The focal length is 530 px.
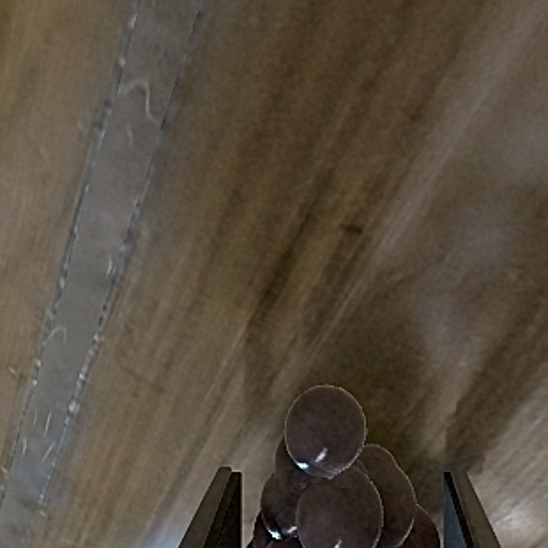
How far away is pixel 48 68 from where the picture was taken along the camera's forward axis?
15.6 cm

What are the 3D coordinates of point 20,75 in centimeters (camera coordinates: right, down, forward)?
(-7.6, -6.1, 16.1)

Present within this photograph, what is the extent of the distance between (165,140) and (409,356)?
9.7 centimetres

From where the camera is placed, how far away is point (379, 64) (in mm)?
120

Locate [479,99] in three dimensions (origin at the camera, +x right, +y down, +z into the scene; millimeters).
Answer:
(49, -42, 115)

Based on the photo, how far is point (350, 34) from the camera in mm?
118

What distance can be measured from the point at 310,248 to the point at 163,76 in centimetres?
6.4

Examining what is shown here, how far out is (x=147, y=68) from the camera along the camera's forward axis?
14.4 centimetres

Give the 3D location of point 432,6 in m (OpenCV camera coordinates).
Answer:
(0.036, -0.062, 0.108)

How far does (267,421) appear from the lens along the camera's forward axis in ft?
0.65

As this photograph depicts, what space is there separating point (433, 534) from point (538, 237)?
92mm

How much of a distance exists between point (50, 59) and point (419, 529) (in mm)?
172

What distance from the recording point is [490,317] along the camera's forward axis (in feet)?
0.48

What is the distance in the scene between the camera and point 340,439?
0.13m

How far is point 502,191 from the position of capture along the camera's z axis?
125 millimetres

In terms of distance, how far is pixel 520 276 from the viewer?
13.6cm
